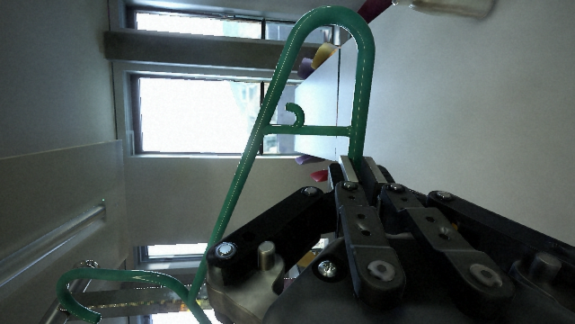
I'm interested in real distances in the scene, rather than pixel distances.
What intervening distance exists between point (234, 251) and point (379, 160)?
4.055 feet

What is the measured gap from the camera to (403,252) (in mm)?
85

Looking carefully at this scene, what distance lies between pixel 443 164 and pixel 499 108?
23.3cm

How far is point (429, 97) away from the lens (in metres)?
0.904

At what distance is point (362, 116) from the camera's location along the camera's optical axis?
145 millimetres

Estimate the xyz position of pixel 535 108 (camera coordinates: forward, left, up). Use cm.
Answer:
(57.8, -53.4, 11.5)

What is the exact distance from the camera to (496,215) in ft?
0.336

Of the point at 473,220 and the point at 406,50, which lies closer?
the point at 473,220

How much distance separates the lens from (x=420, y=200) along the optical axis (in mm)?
121

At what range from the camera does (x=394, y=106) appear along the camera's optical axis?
3.653 feet

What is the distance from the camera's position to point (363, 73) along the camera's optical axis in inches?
5.38

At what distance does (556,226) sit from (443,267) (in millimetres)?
687

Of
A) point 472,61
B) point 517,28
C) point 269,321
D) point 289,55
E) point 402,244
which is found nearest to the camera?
point 269,321

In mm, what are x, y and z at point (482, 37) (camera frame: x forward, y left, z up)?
(705, -514, 328)

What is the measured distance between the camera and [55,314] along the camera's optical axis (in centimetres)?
32.9

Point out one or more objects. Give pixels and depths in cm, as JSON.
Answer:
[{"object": "green coat hanger", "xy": [296, 36], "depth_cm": 13.2}]

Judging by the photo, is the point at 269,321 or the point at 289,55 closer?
the point at 269,321
